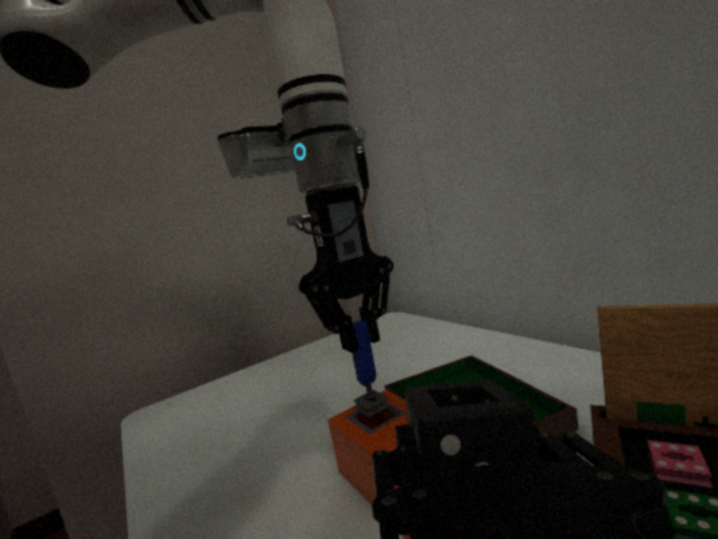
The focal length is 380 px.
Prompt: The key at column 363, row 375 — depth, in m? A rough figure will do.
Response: 0.36 m.

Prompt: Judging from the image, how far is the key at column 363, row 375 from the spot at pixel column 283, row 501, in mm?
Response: 144 mm.

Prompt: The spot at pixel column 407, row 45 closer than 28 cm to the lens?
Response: No.

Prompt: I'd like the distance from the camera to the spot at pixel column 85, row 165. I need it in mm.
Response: 654 mm.

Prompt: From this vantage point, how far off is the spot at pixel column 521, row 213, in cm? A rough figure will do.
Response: 58 cm.

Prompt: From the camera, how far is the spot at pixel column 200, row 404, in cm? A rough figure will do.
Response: 60 cm.

